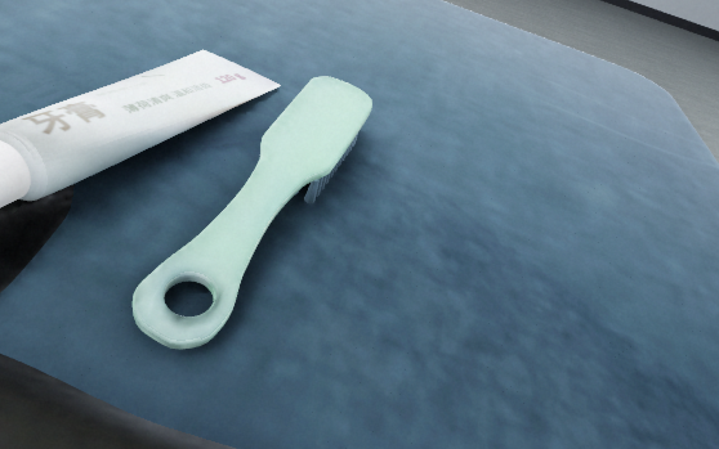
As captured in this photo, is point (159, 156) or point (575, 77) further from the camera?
point (575, 77)

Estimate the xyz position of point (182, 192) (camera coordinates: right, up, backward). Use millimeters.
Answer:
(-72, 13, -210)

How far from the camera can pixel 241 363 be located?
0.161 meters

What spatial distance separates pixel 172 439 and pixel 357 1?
1.431ft

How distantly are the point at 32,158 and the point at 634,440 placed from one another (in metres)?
0.218

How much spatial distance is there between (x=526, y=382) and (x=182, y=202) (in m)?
0.143

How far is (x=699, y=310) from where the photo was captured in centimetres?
25.8

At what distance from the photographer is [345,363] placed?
0.174m

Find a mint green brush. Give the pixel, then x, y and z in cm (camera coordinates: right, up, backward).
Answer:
(327,106), at (-1.6, 5.7, -25.2)

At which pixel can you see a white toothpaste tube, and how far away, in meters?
(130, 108), 0.205 meters

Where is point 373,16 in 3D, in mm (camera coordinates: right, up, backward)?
(11, 179, -449)

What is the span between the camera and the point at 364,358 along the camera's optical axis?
17.7cm

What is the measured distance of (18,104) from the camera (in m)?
0.219

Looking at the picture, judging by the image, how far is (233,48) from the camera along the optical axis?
323 mm

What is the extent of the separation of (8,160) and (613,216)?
0.288 metres

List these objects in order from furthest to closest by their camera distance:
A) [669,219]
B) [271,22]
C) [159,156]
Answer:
[271,22] > [669,219] > [159,156]

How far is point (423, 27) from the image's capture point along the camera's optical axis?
464 millimetres

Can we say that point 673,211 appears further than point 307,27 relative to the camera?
No

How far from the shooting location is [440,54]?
1.388 feet
